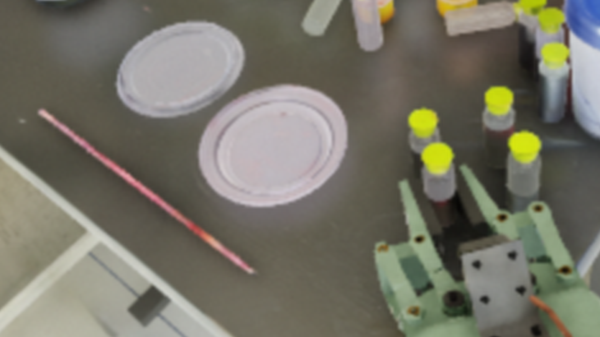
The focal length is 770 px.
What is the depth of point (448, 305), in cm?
35.7
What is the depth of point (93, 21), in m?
0.663
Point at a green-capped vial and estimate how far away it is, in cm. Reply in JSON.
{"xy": [547, 100], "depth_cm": 49.4}
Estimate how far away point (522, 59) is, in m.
0.539
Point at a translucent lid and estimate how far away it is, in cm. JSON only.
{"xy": [172, 77], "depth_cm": 59.6}
